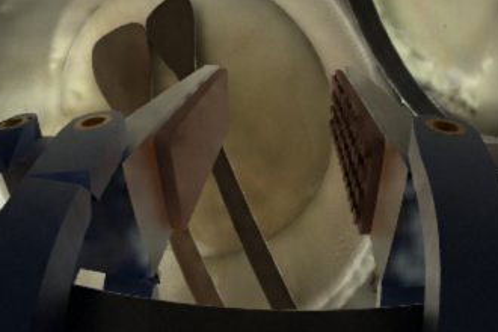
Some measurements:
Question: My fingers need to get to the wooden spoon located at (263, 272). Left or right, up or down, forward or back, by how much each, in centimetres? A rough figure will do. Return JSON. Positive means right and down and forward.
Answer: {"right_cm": -1, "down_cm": 10, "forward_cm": 3}

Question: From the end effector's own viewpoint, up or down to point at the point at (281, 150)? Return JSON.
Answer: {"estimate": "down"}

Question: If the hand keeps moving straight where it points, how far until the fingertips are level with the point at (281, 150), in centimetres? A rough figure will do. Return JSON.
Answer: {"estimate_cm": 11}

